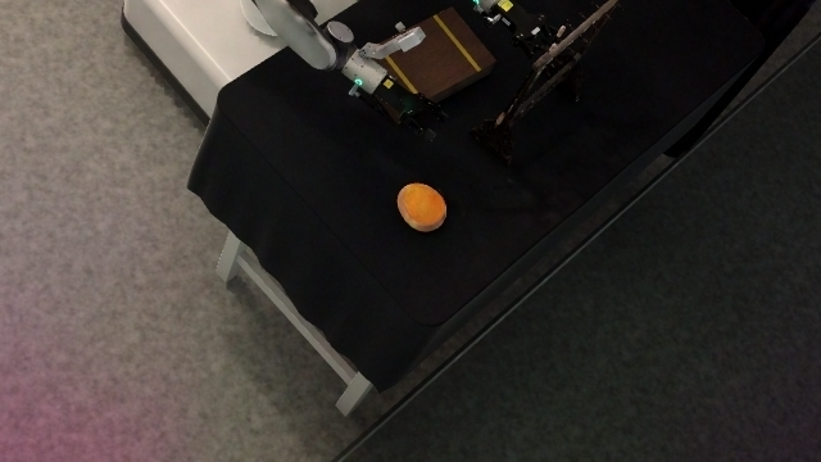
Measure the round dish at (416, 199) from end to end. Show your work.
True size ≈ 9.9 cm
Opposite edges: (397, 207), (446, 207)
Size in pixels = 446 - 397 = 49 px
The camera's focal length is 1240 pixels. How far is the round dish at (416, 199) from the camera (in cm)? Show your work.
Depth = focal length · true size / size in pixels = 1240 · 9.9 / 49 = 250.5 cm
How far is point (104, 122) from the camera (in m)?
3.218
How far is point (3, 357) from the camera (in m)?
2.878
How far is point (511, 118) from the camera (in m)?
2.479
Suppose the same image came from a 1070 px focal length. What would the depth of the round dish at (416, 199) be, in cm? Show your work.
Depth = focal length · true size / size in pixels = 1070 · 9.9 / 49 = 216.2 cm
